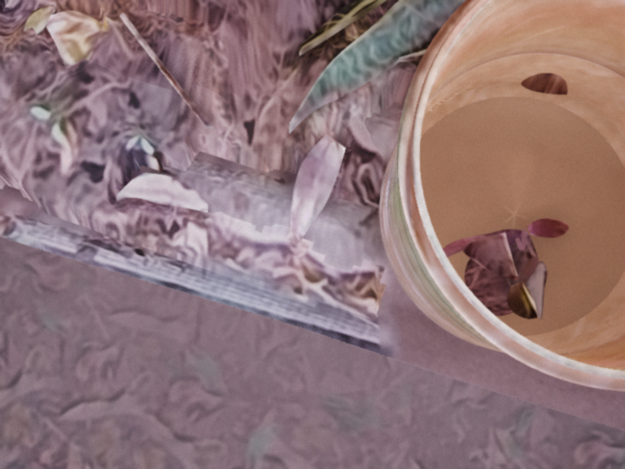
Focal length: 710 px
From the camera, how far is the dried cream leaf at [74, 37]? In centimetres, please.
Close to 46.5 cm.
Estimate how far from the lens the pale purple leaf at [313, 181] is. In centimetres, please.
Looks like 47.3 cm.
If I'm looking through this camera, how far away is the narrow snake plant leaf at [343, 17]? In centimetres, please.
45.4 cm, roughly.
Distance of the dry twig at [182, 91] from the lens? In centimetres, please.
46.0 cm.
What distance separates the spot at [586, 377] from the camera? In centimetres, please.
Roughly 28.4 cm from the viewpoint.
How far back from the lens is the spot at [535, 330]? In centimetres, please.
Roughly 46.0 cm.
